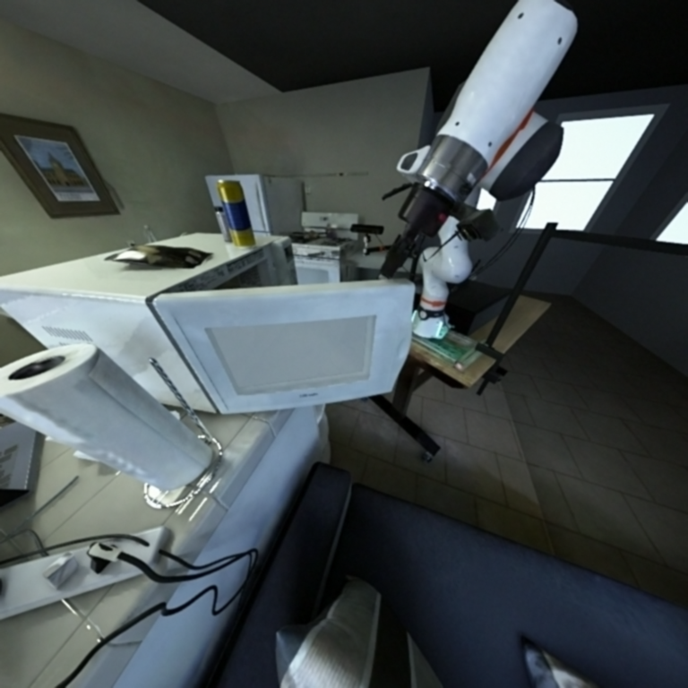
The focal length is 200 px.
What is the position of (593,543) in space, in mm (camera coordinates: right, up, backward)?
(1202, -960, -974)

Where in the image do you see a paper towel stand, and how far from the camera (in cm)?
(184, 402), 35.7 cm

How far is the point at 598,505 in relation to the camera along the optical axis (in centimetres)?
109.1

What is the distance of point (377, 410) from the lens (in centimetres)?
157.1

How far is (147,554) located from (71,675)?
90 millimetres

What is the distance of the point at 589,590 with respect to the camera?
0.583 metres

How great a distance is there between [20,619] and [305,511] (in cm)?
47.7

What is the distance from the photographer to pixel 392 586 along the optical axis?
0.597m

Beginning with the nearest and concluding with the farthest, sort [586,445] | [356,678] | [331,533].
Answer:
[356,678]
[331,533]
[586,445]

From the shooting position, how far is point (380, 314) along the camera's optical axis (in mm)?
377

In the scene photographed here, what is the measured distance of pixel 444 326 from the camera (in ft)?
3.490

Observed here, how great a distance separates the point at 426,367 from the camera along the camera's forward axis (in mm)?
1000

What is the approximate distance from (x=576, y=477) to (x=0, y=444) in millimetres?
2307

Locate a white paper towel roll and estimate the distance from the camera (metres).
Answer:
(74, 403), 0.221 metres

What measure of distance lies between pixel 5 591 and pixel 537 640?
106.4cm

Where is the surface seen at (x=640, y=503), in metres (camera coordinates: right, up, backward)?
(1.610, -0.867, -1.096)

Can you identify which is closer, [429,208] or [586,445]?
[429,208]

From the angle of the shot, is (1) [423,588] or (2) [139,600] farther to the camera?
(1) [423,588]

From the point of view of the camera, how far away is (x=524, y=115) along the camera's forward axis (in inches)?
9.67
